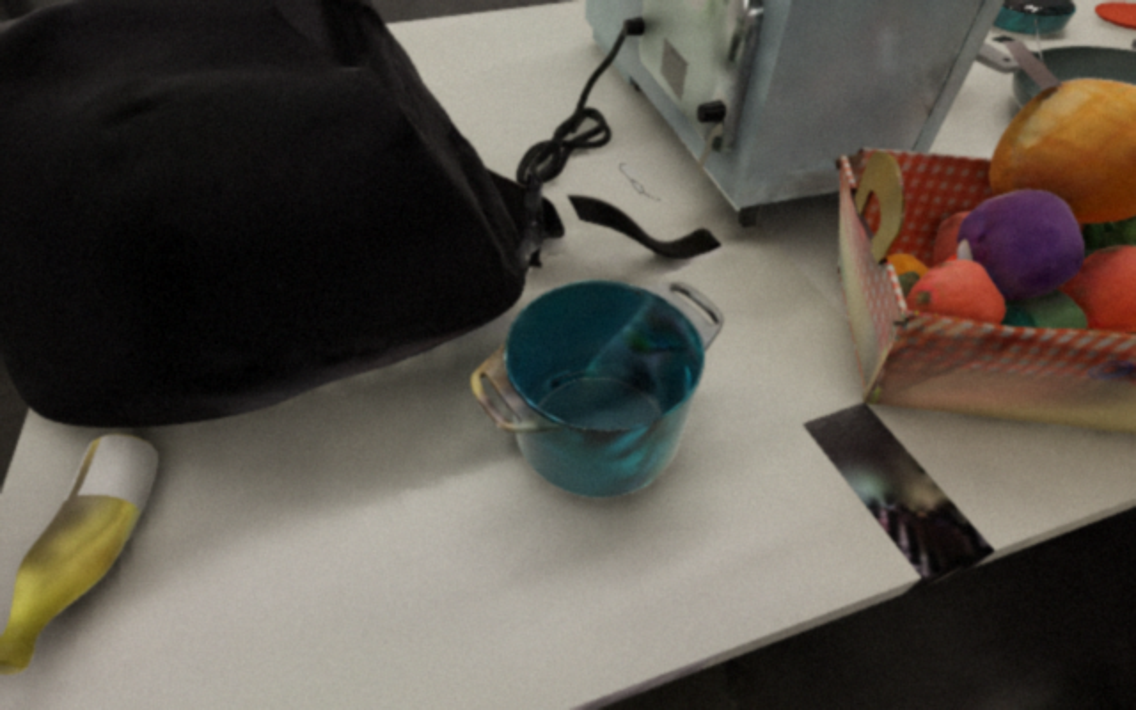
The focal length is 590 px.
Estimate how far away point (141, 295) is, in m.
0.312
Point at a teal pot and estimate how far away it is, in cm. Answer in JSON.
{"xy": [579, 373], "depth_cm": 42.4}
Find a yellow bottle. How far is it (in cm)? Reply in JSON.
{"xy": [91, 552], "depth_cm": 31.7}
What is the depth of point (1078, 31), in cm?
83.6
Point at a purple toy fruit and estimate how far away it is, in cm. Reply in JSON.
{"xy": [1012, 245], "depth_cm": 34.2}
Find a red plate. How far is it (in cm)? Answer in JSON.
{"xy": [1120, 13], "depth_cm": 86.5}
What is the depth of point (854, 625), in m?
1.039
